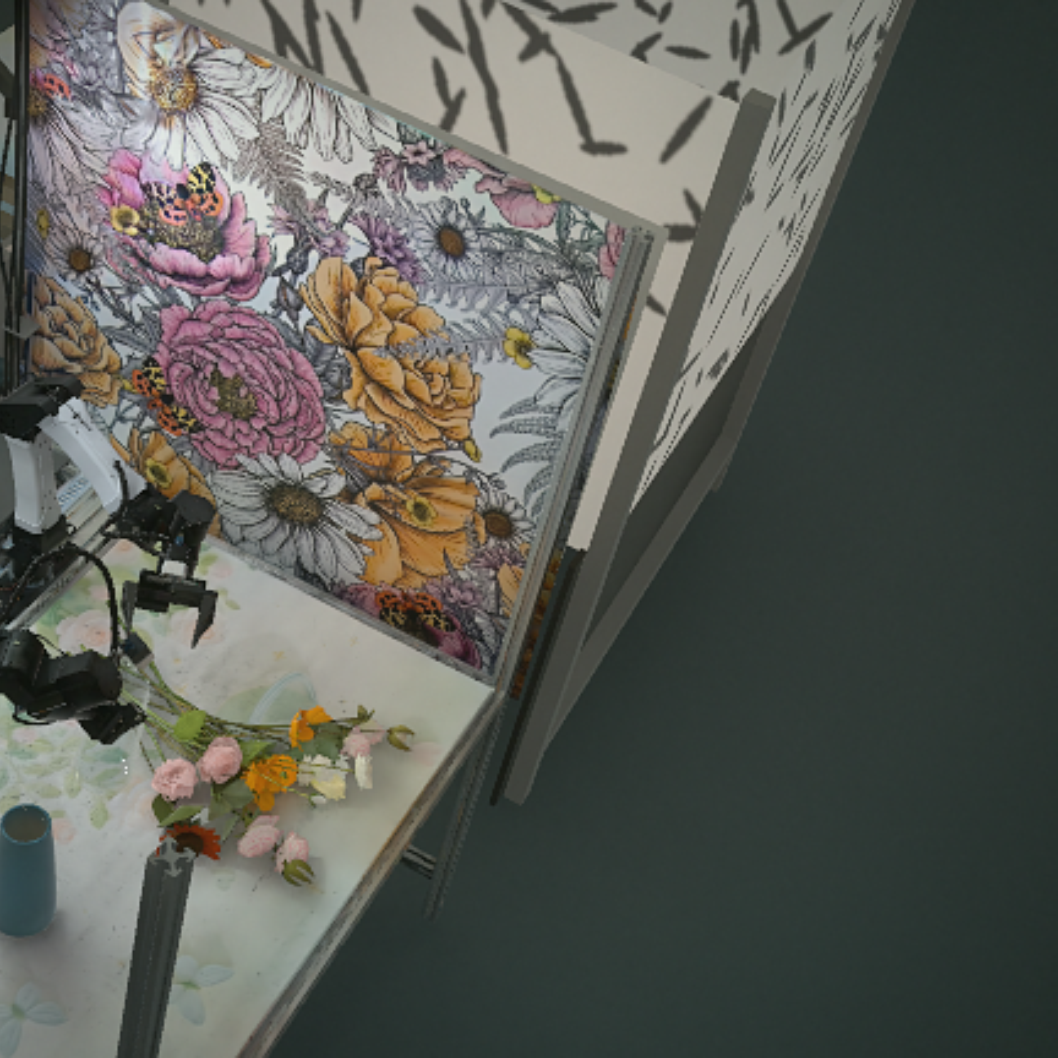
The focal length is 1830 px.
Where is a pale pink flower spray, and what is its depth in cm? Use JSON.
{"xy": [295, 863], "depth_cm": 275.1}
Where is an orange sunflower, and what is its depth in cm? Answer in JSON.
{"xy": [199, 838], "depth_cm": 276.6}
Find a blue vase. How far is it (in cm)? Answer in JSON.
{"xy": [18, 833], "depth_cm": 258.0}
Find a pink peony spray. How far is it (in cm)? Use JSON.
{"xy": [224, 757], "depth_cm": 280.4}
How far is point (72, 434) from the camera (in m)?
2.80
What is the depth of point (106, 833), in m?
2.78
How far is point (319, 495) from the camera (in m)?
3.15
